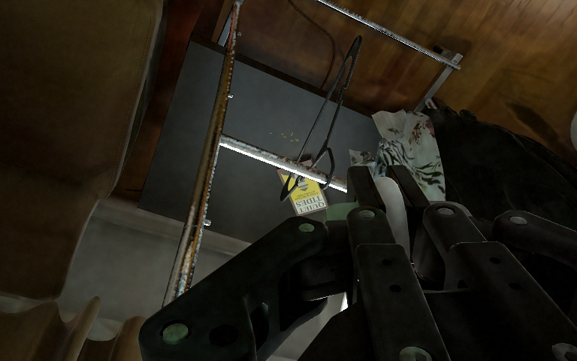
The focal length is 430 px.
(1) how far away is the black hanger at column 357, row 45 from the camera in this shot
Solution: 81.0 centimeters
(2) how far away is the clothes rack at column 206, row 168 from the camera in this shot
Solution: 60.6 centimeters
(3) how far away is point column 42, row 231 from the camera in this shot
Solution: 112.1 centimeters
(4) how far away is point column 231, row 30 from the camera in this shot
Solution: 108.1 centimeters
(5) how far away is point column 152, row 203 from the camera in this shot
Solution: 131.8 centimeters
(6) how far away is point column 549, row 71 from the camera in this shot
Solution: 158.1 centimeters
